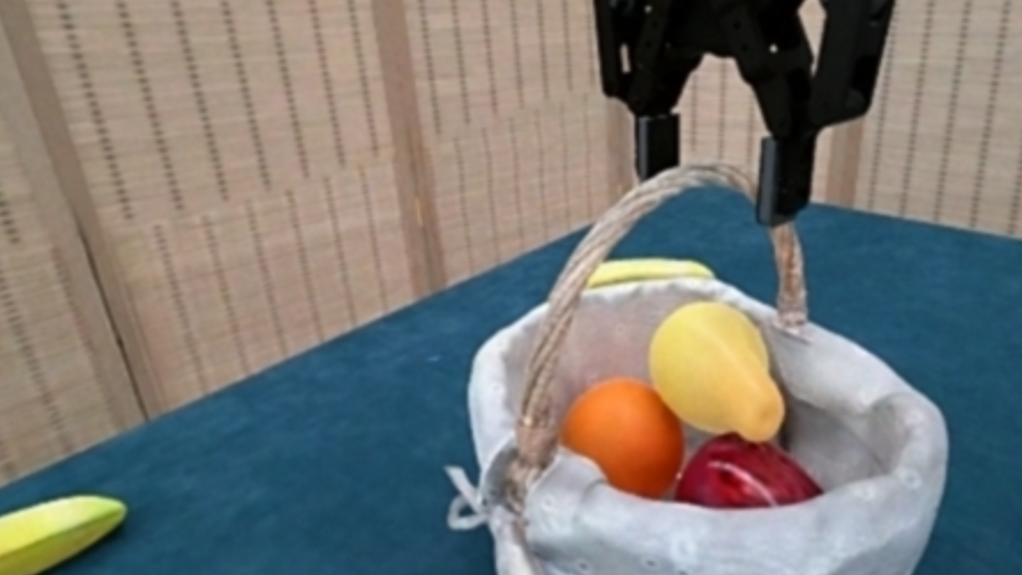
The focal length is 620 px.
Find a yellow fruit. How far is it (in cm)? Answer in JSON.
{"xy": [702, 372], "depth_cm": 32.8}
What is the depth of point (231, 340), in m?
1.03
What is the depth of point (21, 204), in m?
0.82
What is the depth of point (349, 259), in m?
1.14
